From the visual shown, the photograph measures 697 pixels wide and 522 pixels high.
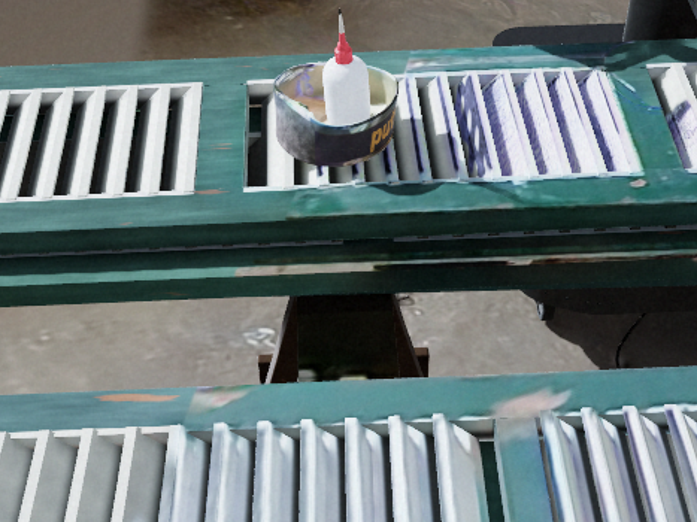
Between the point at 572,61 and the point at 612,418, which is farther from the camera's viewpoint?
the point at 572,61

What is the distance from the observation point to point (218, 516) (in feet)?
3.447

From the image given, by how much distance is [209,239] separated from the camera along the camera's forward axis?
1.339m

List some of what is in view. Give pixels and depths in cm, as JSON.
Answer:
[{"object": "putty tin can", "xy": [308, 121], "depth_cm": 136.0}, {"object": "green slatted panel", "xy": [141, 282], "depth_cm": 131.5}, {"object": "white squeeze glue bottle", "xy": [341, 82], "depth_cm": 135.8}]

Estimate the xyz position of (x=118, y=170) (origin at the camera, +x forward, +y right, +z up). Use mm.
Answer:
(1389, -282, 111)

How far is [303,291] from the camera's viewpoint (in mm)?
1336

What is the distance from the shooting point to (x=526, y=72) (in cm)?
151.4

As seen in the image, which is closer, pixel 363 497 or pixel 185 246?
pixel 363 497

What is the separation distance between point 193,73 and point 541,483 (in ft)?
2.502

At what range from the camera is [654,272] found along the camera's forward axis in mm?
1337

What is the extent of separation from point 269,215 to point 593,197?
15.12 inches

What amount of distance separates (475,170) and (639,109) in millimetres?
239

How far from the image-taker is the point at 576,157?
1.410 m

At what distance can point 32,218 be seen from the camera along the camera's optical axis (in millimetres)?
1335

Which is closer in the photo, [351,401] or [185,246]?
[351,401]

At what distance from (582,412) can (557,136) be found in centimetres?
42.7

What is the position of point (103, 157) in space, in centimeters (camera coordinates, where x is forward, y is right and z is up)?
(145.0, -31.3, 13.3)

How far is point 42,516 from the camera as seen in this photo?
1.068m
